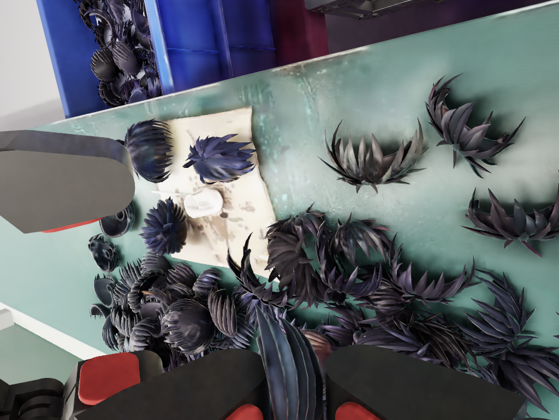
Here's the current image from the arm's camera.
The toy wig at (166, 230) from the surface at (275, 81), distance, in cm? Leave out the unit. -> 18.7
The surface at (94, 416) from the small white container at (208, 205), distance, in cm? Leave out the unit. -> 30.1
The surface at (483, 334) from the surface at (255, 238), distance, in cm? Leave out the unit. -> 21.3
